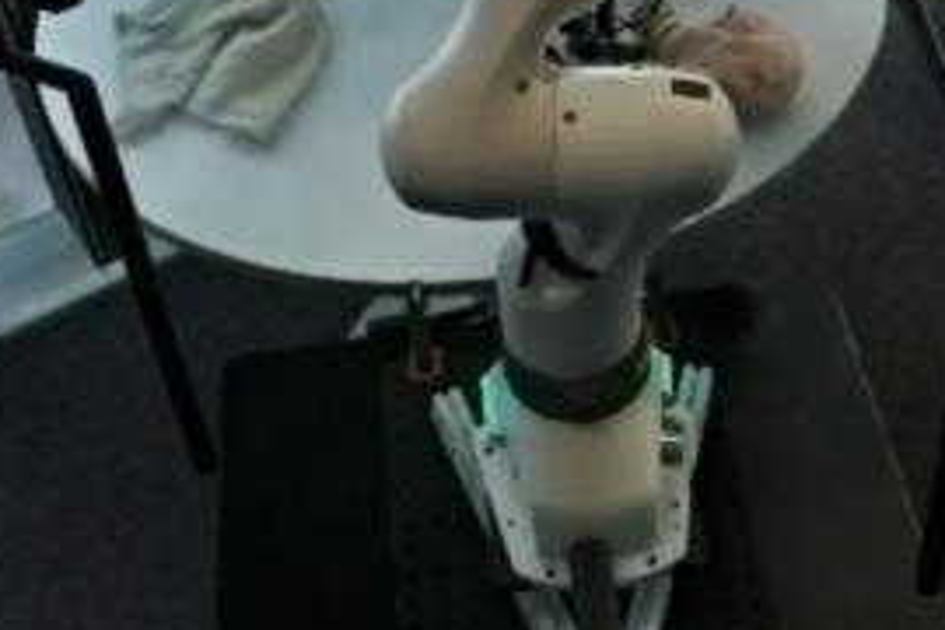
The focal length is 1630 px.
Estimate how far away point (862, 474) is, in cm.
143.4
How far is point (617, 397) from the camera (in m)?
1.260
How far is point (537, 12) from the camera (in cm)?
108.6
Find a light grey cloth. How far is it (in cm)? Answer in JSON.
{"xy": [257, 33], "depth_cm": 182.3}
